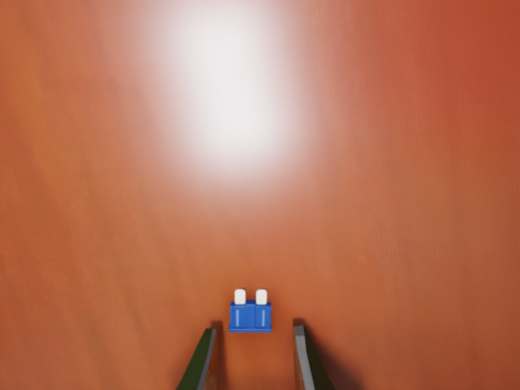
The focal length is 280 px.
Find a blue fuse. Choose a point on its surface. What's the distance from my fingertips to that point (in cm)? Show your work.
Where the fingertips would meet: at (257, 350), depth ≈ 12.5 cm
Blue fuse: at (248, 311), depth ≈ 12.6 cm
Forward = object depth - fingertip depth = 12.6 - 12.5 = 0.1 cm
Right of the fingertips ≈ -0.4 cm
Down from the fingertips ≈ -1.7 cm
Total distance = √(forward² + right² + down²) = √(0.1² + (-0.4)² + (-1.7)²) = 1.7 cm
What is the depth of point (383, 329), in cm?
13.4
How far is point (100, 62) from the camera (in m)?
0.112
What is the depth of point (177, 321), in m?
0.131
